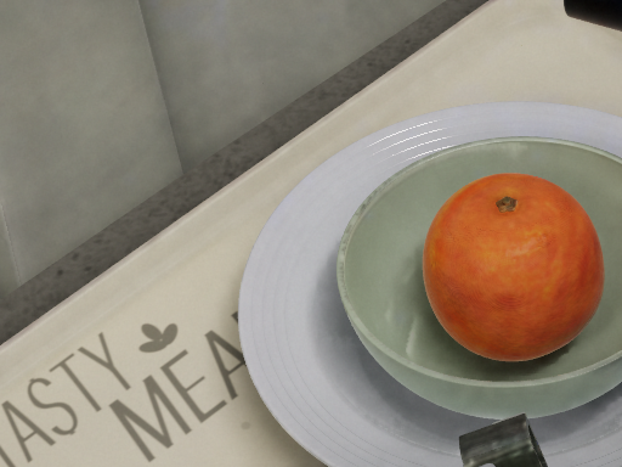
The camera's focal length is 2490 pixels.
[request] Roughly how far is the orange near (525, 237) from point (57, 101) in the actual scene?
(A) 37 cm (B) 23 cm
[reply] (B)
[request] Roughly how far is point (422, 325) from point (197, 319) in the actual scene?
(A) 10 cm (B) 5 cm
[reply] (A)
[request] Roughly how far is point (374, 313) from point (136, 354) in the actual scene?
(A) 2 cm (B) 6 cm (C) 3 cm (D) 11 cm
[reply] (D)
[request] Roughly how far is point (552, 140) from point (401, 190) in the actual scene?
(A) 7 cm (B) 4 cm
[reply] (A)
